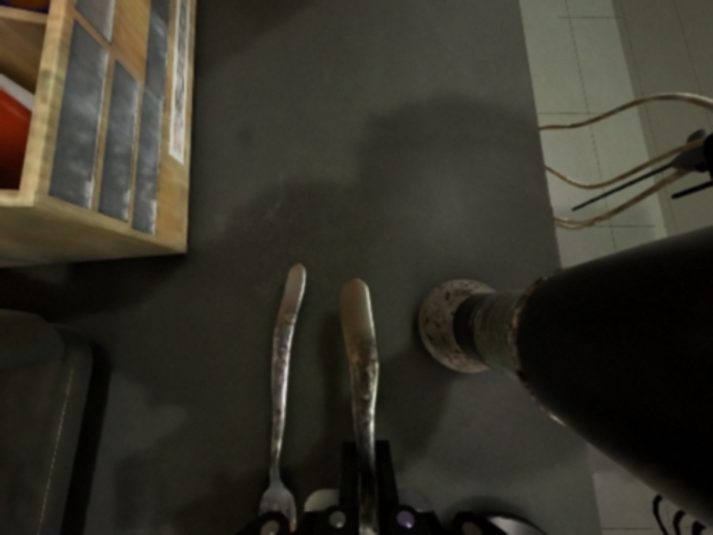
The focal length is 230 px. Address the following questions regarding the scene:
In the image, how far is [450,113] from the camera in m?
0.193

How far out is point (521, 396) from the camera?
0.158m

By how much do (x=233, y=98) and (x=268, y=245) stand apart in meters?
0.134

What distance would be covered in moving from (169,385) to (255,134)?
199 millimetres

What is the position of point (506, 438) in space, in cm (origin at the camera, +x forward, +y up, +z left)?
(15.3, -11.4, -10.0)

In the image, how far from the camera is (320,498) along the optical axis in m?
0.084

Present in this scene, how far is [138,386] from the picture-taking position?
0.519 ft

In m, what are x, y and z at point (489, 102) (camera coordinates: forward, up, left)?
(0.195, 0.140, -0.113)

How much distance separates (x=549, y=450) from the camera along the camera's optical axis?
5.99 inches

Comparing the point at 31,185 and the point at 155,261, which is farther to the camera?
the point at 155,261

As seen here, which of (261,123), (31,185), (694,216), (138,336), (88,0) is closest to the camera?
(31,185)

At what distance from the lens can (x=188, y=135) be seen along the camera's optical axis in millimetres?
179

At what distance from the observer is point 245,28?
20.7 centimetres

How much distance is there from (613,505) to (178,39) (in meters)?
1.728

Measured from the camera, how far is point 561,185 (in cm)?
110.5

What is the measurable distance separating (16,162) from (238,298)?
127 millimetres

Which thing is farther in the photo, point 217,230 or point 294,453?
point 217,230
